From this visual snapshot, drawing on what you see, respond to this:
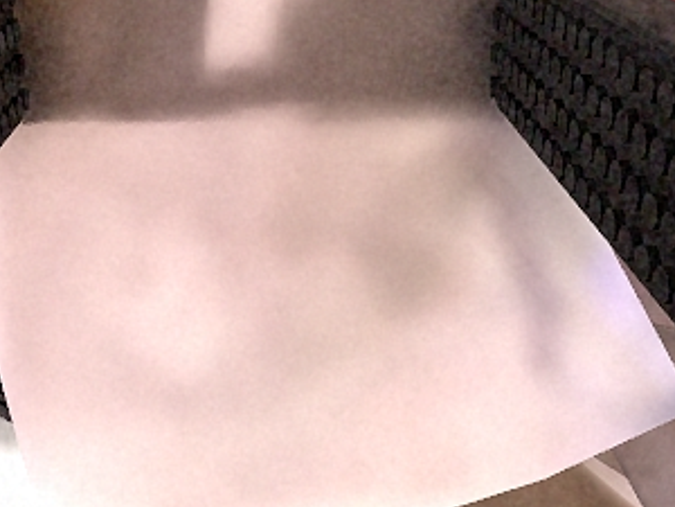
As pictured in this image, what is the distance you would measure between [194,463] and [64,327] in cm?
2.6

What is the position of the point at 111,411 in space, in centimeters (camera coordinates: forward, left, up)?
(12.7, 3.2, -2.2)

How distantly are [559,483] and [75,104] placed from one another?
65.7 centimetres

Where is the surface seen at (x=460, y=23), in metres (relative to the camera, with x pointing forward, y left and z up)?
(0.126, -0.017, 0.033)

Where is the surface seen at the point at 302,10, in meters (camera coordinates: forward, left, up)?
(0.124, 0.005, 0.034)

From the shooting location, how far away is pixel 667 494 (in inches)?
20.33

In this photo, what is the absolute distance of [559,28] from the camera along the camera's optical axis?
9.5 centimetres

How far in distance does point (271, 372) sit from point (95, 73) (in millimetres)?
49

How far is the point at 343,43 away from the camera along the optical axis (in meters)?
0.125

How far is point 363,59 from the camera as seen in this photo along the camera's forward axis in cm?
12.5

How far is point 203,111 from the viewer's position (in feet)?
0.408

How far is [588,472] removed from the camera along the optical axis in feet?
2.366

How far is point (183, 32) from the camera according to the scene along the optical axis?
12.3 cm

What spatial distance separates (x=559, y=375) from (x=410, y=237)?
0.095ft

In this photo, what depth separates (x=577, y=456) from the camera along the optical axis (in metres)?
0.131

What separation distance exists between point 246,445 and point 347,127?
0.047 metres

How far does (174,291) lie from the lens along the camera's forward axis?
0.413ft

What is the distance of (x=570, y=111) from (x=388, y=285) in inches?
1.66
